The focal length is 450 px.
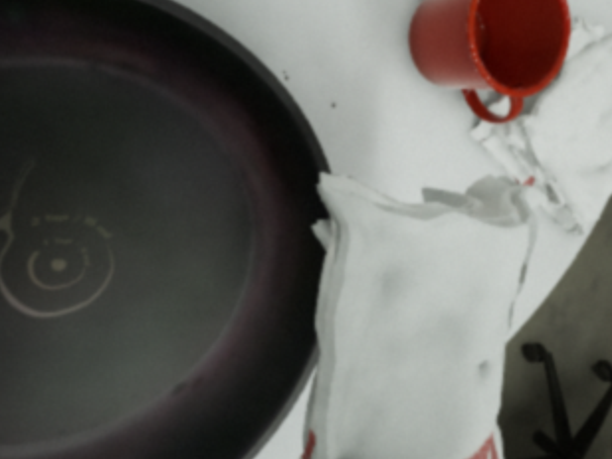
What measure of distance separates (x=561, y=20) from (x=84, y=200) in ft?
1.087

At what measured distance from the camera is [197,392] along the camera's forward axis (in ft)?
1.099

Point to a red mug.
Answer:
[466,38]

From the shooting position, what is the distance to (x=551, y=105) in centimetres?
35.3

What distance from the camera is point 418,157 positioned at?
0.357 meters

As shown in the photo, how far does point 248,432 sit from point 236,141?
0.591 feet

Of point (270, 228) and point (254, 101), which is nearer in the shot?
point (254, 101)

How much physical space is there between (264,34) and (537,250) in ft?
1.094

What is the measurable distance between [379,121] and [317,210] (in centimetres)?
10.0

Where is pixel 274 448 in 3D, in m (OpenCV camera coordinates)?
(-0.018, 0.156, 0.390)

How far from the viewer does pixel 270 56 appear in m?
0.294

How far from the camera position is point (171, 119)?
0.280 meters

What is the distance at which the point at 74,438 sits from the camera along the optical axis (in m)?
0.322

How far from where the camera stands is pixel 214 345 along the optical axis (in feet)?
1.100

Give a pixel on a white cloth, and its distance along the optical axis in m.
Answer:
[410, 394], 0.113 m

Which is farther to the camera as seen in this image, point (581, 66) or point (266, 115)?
point (581, 66)

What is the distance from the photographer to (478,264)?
0.105 m

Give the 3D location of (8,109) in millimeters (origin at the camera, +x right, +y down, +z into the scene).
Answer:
(-157, -70, 253)
